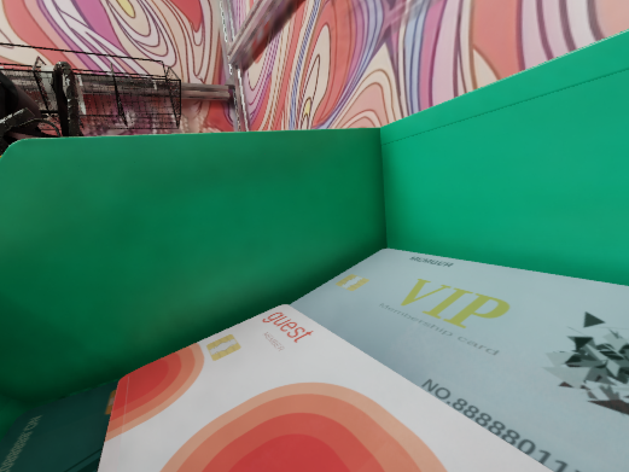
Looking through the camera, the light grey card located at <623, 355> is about 0.051 meters away.
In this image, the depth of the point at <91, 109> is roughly 0.593 meters.
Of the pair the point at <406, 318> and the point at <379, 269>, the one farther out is the point at <379, 269>.
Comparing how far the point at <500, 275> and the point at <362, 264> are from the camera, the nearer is the point at <500, 275>.
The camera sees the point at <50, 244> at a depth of 0.072 meters.
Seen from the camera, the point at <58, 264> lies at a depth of 0.074 meters.
